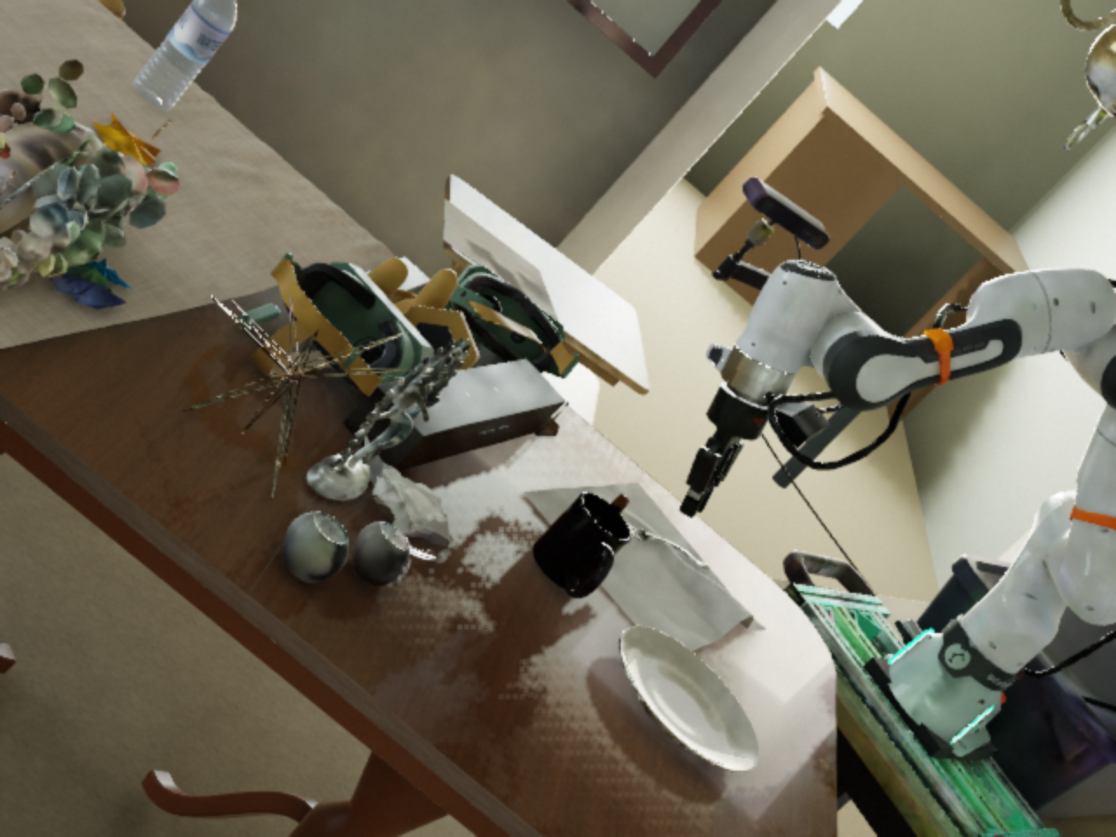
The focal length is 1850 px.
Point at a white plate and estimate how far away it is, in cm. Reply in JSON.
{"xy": [679, 714], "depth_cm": 216.4}
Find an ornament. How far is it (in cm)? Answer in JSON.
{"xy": [349, 475], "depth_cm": 201.2}
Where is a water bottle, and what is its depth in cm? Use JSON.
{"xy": [197, 28], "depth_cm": 241.4}
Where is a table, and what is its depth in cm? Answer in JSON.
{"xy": [590, 314], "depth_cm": 353.2}
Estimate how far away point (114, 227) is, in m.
1.96
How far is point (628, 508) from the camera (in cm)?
257.6
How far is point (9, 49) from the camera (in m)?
2.29
